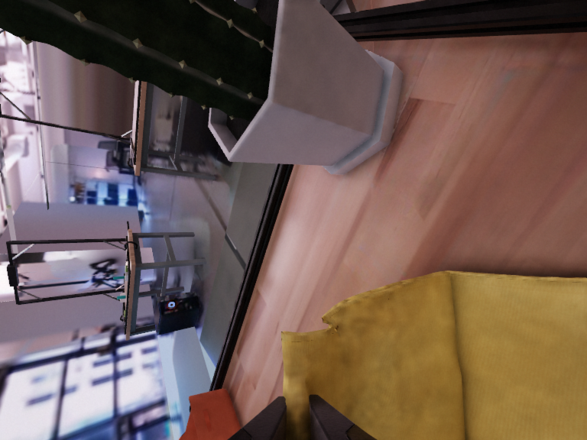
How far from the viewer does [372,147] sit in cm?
23.5

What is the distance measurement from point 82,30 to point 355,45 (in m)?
0.17

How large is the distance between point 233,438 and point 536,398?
0.19 meters

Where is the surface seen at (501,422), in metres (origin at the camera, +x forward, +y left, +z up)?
(0.160, -0.136, -0.133)

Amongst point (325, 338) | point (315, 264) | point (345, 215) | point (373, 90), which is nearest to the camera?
point (325, 338)

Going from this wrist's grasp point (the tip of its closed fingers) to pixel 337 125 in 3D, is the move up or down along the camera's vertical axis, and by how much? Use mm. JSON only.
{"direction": "up", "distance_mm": 156}

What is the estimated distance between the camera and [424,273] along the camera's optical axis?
21.1cm

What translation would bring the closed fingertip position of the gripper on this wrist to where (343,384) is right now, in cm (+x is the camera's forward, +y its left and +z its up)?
(2.4, -2.5, -0.7)

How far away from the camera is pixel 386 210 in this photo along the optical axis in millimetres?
242

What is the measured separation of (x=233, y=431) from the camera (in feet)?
1.53

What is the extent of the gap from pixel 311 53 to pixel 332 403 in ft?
0.68

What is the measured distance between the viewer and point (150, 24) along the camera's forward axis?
133mm

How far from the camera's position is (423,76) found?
0.708 ft

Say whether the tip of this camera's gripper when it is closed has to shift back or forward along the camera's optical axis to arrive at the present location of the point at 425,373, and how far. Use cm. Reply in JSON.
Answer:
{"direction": "forward", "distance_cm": 5.0}

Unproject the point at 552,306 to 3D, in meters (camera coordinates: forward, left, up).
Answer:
(0.143, -0.152, -0.051)

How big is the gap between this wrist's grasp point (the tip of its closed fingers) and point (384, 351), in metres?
0.06

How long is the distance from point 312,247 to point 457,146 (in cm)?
19.5

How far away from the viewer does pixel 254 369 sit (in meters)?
0.45

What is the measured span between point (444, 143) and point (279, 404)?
0.705ft

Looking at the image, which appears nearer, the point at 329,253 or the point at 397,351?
the point at 397,351

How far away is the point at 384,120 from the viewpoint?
8.80 inches

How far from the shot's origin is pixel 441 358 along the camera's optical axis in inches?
6.58

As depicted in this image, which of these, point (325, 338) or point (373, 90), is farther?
point (373, 90)

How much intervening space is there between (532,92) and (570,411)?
19.3 cm

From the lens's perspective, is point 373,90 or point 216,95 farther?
point 373,90

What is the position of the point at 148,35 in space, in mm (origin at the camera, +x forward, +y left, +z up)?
(133, 79, 100)

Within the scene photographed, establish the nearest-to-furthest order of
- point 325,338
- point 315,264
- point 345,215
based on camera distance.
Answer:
point 325,338 → point 345,215 → point 315,264
